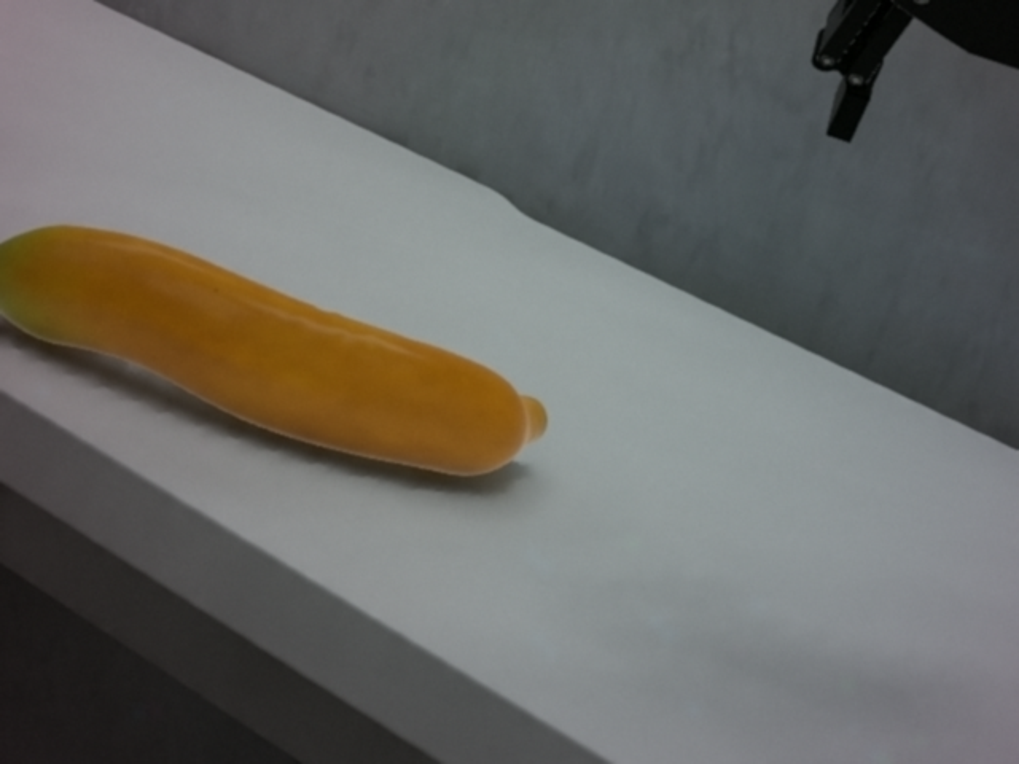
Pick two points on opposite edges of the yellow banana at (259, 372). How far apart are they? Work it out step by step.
Real size ≈ 4.0 cm
Edge pixels: (242, 419), (288, 296)
Apparent size = √((288 - 242)² + (419 - 296)²) = 131 px
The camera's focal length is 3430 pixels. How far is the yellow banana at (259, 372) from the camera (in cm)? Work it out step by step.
Depth = focal length × real size / apparent size = 3430 × 4.0 / 131 = 104.7 cm
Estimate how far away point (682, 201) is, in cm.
161.0
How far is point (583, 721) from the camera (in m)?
0.85
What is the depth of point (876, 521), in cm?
119.7
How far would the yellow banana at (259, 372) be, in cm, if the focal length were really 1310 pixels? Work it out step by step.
Depth = focal length × real size / apparent size = 1310 × 4.0 / 131 = 40.0 cm
